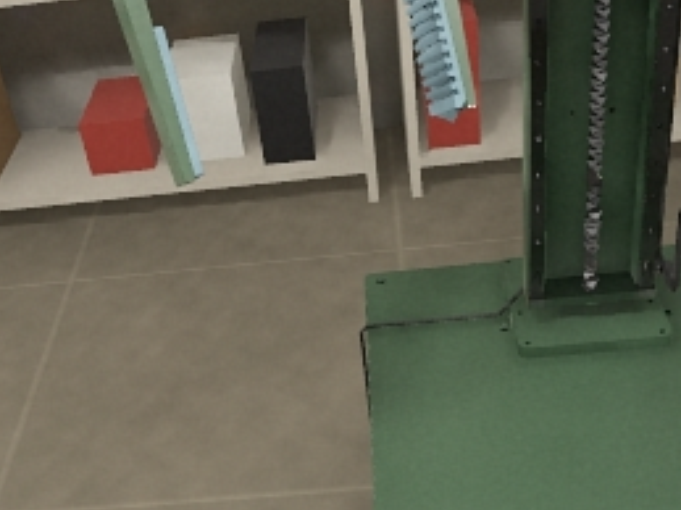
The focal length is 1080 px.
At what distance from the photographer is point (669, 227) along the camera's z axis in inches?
74.49

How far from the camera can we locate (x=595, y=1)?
1055 mm

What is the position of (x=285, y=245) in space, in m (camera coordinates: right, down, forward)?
(-0.102, -0.014, 1.980)

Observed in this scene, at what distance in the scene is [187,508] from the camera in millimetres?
1417

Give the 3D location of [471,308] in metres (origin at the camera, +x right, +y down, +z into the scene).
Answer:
(0.158, 0.067, 1.308)

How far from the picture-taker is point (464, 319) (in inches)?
50.57

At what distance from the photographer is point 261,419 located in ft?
5.127

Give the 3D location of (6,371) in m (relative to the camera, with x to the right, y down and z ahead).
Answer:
(-0.546, 0.192, 1.734)

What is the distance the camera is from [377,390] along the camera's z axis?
1.193 metres

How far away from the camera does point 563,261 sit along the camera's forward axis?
123.6 cm

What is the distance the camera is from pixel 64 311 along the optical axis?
6.138 feet

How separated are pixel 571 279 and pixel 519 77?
1.130m

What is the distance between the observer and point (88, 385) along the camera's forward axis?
1.680 meters

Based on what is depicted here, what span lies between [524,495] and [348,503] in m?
0.413

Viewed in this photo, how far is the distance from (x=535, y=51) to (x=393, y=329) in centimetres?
37.7
